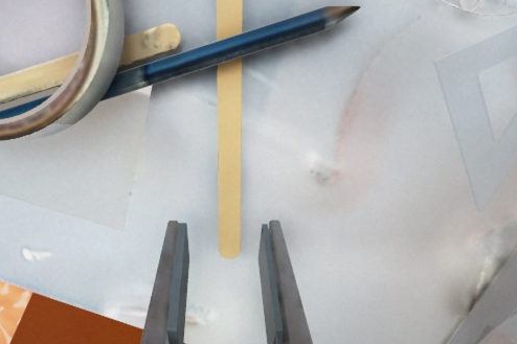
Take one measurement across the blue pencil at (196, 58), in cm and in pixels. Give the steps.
Real size ≈ 9.5 cm
Opposite edges: (108, 87), (360, 6)
Apparent size = √((360 − 108)² + (87 − 6)²) = 265 px
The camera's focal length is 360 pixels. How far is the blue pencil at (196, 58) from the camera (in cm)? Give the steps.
Depth = focal length × real size / apparent size = 360 × 9.5 / 265 = 12.9 cm
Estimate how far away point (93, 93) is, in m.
0.124
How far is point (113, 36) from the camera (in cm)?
11.9
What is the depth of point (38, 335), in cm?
57.2
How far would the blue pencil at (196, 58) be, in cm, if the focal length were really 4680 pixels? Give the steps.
Depth = focal length × real size / apparent size = 4680 × 9.5 / 265 = 167.8 cm
